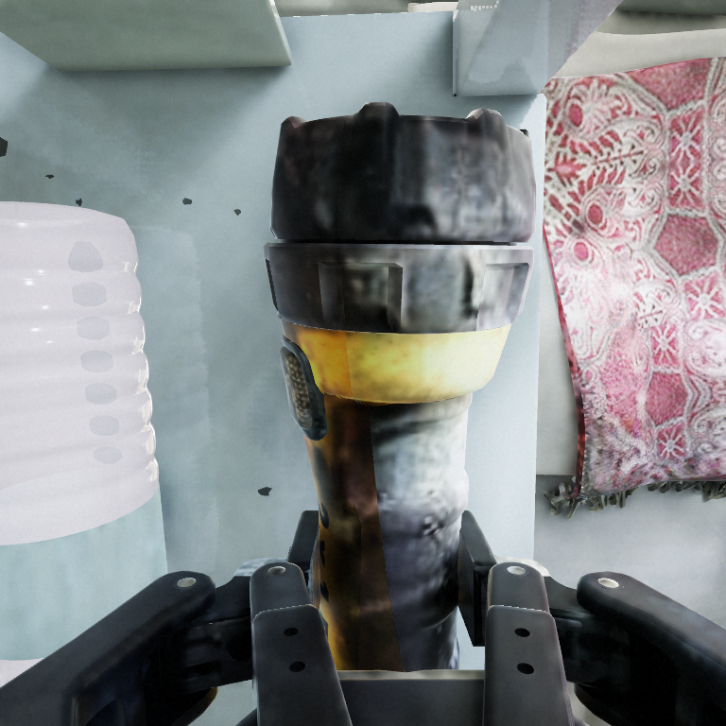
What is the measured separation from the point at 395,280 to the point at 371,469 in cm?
4.9

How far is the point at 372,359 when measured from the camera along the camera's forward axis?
109 millimetres

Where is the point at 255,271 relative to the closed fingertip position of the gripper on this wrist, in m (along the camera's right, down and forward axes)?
(-0.048, -0.091, 0.030)

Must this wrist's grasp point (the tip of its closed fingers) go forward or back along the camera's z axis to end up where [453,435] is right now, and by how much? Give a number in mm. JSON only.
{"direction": "back", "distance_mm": 34}

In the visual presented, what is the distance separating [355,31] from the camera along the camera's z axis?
6.94 inches

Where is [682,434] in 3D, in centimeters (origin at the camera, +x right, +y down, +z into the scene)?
(26.1, 5.8, 41.2)

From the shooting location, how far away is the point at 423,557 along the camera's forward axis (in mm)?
130

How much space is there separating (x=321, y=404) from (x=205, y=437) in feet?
0.32

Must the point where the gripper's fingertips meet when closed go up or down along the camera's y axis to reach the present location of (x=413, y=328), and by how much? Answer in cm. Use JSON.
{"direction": "up", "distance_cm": 6.4}

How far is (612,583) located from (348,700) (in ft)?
0.20

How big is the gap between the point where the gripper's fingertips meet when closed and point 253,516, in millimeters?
70

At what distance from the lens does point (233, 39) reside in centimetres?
15.8

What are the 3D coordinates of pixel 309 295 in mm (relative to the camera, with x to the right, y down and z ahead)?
(-11, -14, 107)

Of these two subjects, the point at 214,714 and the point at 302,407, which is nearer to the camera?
the point at 302,407

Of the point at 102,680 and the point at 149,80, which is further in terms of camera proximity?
the point at 149,80

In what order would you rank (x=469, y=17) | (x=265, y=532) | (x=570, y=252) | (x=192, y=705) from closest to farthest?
(x=192, y=705)
(x=469, y=17)
(x=265, y=532)
(x=570, y=252)

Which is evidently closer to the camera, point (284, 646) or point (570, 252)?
point (284, 646)

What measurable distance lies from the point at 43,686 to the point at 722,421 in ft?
1.54

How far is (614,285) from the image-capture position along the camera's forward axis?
1.241ft

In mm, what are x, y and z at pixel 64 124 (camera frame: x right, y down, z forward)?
(-108, -87, 183)

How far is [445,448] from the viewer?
126mm

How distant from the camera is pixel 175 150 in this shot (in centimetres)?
18.4

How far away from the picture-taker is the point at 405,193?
9.8 centimetres

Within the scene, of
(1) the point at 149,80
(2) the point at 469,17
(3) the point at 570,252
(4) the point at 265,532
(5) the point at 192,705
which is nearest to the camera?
(5) the point at 192,705

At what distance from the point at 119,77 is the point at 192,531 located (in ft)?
0.57

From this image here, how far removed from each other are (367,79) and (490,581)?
0.544 feet

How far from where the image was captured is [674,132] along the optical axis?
374mm
